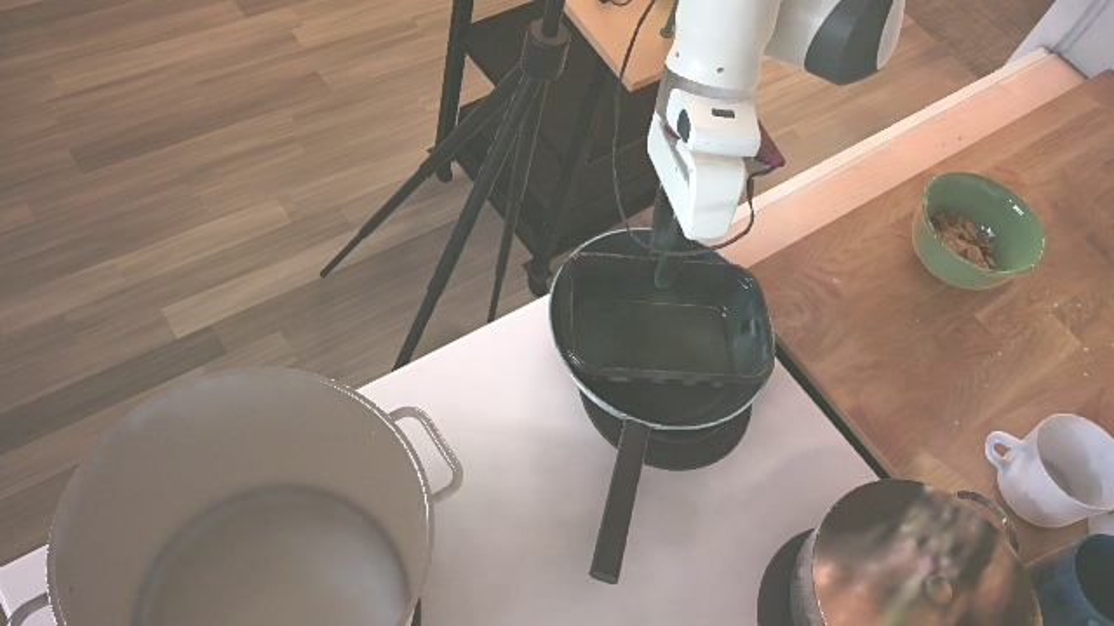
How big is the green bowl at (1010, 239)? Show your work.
True size ≈ 15.2 cm
Edge pixels: (915, 210), (1041, 259)
Size in pixels = √((1041 - 915)² + (259 - 210)²) = 135 px
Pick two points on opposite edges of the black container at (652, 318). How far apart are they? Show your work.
True size ≈ 22.2 cm
Edge pixels: (560, 314), (770, 325)
Size in pixels = √((770 - 560)² + (325 - 314)²) = 210 px
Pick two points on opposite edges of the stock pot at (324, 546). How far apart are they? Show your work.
True size ≈ 24.5 cm
Edge pixels: (61, 496), (450, 496)
Size in pixels = 450 - 61 = 389 px
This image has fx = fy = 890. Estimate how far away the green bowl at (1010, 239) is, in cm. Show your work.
Depth = focal length × true size / size in pixels = 890 × 15.2 / 135 = 100.2 cm
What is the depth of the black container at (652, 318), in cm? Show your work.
Depth = focal length × true size / size in pixels = 890 × 22.2 / 210 = 94.1 cm
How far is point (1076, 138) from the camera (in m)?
1.30
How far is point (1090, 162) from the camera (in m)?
1.28
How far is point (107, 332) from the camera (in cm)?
184.0
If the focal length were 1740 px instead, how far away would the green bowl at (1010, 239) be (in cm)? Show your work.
Depth = focal length × true size / size in pixels = 1740 × 15.2 / 135 = 195.9 cm
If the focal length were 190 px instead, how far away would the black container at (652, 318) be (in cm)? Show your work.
Depth = focal length × true size / size in pixels = 190 × 22.2 / 210 = 20.1 cm
